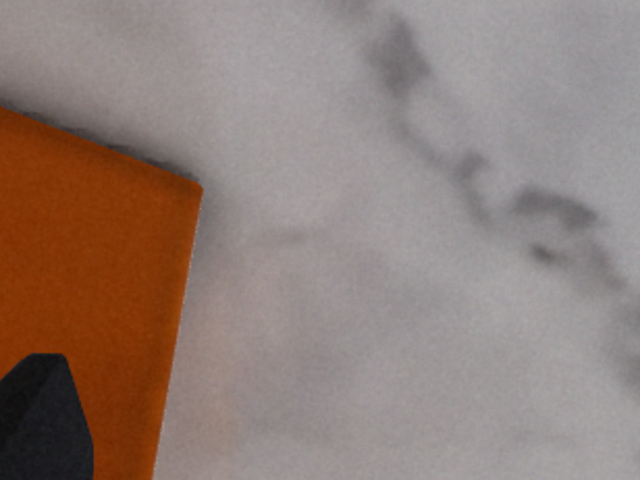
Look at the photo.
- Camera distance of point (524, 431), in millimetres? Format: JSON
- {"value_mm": 296}
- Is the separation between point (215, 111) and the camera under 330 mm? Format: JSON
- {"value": true}
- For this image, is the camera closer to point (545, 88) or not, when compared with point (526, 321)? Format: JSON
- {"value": true}
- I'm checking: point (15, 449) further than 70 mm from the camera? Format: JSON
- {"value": true}
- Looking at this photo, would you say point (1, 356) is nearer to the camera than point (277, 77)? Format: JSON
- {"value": true}
